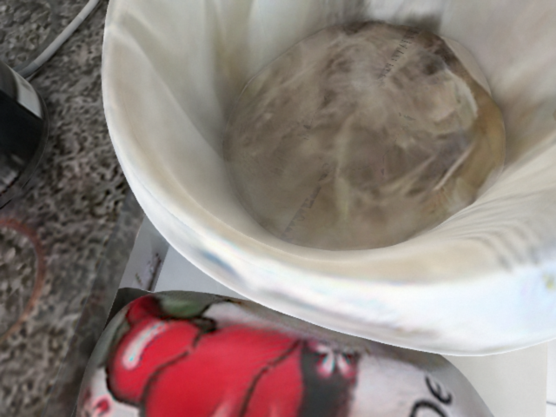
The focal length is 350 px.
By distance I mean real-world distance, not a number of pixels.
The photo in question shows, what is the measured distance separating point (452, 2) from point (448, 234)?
13.2 cm

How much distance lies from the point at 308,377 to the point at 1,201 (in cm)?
16.3

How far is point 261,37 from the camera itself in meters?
0.204

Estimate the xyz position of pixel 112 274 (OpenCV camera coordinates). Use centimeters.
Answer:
(-7.6, 3.0, 16.1)

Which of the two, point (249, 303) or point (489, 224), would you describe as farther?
point (249, 303)

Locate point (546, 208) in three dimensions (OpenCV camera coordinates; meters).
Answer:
(0.070, 0.000, 0.091)

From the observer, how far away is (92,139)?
0.176 m

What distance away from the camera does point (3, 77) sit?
15.7cm

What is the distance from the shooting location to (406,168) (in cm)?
17.8

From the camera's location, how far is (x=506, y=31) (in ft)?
0.523

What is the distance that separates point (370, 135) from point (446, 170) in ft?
0.137

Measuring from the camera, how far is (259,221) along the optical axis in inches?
7.62

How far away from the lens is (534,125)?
0.164m

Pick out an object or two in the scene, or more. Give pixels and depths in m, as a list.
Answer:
- white cable [33,66]: 0.194 m

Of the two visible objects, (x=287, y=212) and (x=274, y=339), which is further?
(x=287, y=212)

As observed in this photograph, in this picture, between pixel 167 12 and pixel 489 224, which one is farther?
pixel 167 12

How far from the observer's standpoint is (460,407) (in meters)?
0.137

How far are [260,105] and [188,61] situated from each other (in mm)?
56
